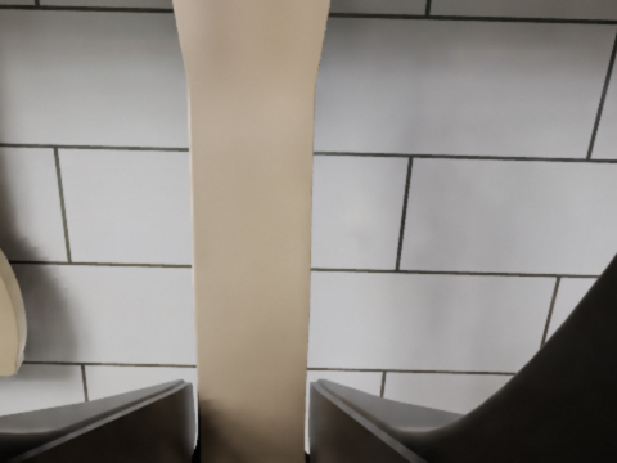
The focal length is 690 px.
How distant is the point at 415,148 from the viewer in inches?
7.58

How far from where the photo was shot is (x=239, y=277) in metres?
0.09

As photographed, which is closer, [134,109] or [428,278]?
[134,109]

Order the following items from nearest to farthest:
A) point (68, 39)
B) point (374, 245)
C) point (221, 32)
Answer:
1. point (221, 32)
2. point (68, 39)
3. point (374, 245)

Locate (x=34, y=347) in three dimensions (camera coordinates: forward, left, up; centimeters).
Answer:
(21.8, 8.8, -3.7)

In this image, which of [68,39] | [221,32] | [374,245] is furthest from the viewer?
[374,245]

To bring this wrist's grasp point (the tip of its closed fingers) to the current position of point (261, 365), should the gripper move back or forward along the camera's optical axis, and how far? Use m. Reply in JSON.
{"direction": "back", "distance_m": 0.018}

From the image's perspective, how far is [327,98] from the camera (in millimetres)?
185

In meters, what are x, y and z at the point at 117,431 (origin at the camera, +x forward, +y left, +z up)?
(0.064, 0.018, -0.019)

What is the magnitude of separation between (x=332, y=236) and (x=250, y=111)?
0.12 meters

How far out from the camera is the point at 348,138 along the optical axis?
0.625 feet

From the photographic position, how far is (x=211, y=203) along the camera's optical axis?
0.281 ft

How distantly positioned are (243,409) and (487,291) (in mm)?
132

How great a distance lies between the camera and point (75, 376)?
0.22m

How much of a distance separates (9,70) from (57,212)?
4.2 centimetres

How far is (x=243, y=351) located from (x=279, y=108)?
0.112ft

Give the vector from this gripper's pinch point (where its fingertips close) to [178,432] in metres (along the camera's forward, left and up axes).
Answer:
(-0.020, 0.008, 0.001)

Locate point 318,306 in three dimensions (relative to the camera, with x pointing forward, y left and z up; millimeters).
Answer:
(215, -3, -23)

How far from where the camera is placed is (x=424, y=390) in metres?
0.23

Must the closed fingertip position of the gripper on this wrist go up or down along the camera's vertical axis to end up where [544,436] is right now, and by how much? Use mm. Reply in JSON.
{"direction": "up", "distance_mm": 21}

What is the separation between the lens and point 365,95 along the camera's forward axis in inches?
7.30

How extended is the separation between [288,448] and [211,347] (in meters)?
0.02

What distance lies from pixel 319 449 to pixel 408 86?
11.6 centimetres

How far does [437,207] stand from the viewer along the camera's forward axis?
201 millimetres

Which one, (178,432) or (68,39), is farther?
(68,39)

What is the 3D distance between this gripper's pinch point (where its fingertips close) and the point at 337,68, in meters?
0.10
